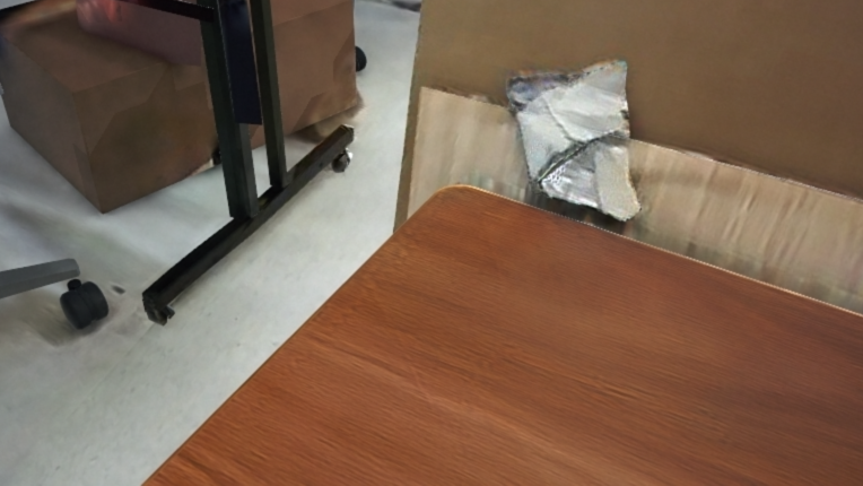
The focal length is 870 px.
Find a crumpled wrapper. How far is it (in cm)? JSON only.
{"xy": [603, 171], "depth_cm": 32.4}
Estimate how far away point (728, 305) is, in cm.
28.3
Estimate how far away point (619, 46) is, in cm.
31.6
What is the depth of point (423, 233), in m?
0.314
